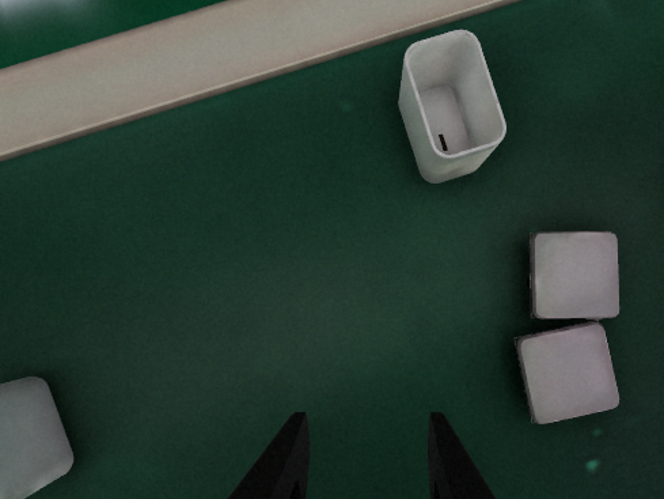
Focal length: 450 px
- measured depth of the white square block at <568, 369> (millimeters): 171
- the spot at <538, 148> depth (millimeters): 200
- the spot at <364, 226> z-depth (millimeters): 205
